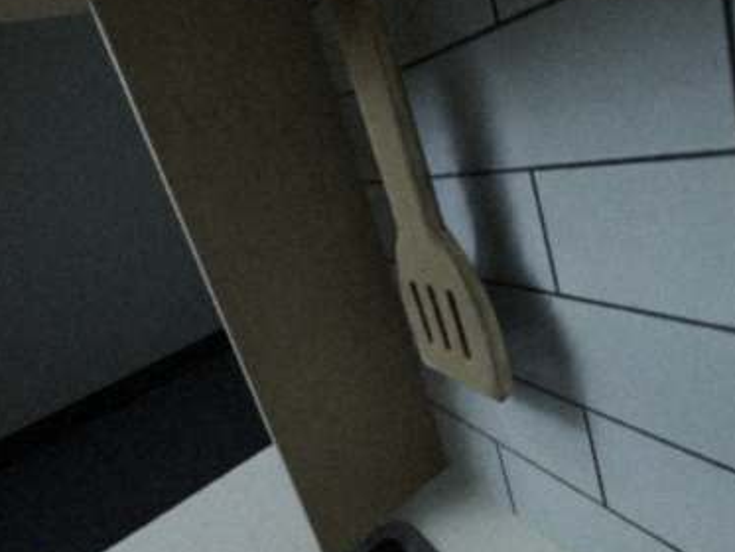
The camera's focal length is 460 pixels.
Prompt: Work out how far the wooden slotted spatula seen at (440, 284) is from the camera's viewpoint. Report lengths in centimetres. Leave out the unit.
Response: 13.8

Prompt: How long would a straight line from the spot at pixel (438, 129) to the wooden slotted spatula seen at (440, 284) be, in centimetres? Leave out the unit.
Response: 5.0

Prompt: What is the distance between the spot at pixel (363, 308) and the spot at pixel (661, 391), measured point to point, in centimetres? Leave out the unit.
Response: 12.2

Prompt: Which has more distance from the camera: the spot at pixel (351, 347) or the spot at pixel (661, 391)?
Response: spot at pixel (351, 347)

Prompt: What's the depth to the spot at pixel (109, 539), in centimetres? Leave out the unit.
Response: 122.7

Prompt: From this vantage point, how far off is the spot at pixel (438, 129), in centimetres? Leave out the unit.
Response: 14.4

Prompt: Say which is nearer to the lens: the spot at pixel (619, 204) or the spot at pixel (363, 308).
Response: spot at pixel (619, 204)

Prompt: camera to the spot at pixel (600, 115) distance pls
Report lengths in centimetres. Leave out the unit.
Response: 9.5

